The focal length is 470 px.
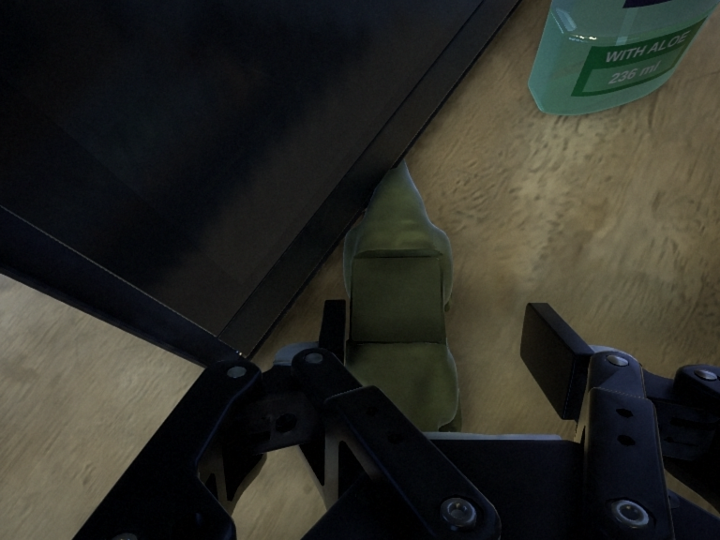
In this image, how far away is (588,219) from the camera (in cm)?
22.0

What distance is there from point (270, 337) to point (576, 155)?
172 millimetres

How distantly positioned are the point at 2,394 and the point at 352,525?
0.728 feet

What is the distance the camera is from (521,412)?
19.3 cm

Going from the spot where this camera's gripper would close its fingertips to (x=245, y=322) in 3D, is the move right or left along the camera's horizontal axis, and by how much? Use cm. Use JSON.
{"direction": "left", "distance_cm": 6.7}

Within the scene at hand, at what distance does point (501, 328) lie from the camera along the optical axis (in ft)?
0.677

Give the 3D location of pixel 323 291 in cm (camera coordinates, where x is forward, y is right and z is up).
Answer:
(22.2, -1.7, -1.0)

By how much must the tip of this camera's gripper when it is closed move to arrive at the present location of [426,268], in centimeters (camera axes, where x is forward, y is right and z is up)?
(-0.6, -0.3, 1.8)

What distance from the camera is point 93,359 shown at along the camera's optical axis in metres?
0.223

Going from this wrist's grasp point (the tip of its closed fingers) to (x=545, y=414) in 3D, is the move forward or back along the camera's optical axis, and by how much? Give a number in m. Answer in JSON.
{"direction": "forward", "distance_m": 0.022}

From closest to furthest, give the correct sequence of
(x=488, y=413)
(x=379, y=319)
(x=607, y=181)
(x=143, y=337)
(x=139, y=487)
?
(x=139, y=487) < (x=143, y=337) < (x=379, y=319) < (x=488, y=413) < (x=607, y=181)

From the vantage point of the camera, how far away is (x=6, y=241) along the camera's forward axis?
10.0cm

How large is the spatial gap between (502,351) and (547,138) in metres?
0.112

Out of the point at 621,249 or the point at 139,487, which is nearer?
the point at 139,487

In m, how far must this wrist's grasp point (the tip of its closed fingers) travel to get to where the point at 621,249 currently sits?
0.104

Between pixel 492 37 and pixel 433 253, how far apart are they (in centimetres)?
13.6

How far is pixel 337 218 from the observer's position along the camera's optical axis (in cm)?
19.1

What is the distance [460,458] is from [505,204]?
6.35 inches

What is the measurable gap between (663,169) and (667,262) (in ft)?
0.158

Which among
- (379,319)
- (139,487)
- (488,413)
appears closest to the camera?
(139,487)

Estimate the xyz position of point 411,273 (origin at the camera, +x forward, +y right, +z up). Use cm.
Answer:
(16.4, 1.8, -0.1)

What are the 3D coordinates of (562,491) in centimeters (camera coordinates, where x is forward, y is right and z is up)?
(8.3, 3.5, -3.9)

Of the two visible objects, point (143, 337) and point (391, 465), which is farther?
point (143, 337)

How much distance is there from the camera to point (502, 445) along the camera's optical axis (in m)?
0.094

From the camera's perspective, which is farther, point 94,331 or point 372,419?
point 94,331

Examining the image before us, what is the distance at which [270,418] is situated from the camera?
0.371 feet

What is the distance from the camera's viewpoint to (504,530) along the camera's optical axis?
0.075 metres
